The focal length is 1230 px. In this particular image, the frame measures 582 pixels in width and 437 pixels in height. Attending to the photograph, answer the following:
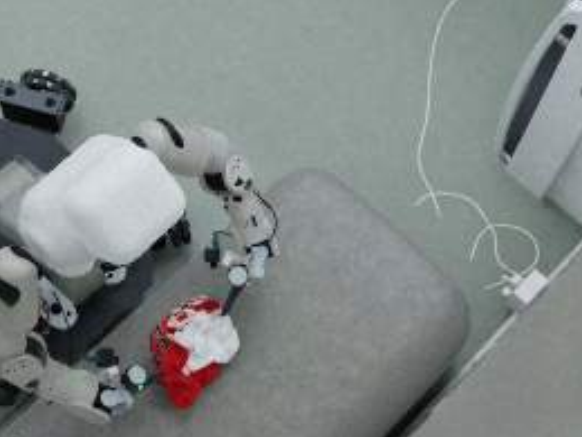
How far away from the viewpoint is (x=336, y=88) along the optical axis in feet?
10.847

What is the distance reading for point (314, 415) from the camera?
2545 millimetres

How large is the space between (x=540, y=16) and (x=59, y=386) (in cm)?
183.5

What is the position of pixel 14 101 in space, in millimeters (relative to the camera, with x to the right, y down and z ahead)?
(-689, -290, 3052)

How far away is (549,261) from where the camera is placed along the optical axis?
3.141 meters

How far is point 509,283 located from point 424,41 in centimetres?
77.1

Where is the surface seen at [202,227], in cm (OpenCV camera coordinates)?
(-22.5, 2.3, 311.6)

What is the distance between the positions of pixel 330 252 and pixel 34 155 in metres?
0.824

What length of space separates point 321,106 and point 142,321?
926mm

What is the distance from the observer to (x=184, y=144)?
2278 millimetres

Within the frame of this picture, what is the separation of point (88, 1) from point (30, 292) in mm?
1411

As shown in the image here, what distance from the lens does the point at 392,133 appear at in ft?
10.701

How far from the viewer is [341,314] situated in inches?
103.24

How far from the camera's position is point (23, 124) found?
314.9cm

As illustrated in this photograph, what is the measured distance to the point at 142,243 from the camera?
6.612ft

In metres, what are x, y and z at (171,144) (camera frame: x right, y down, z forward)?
(-0.220, -0.135, 2.248)

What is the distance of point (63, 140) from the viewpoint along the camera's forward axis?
319.1 cm
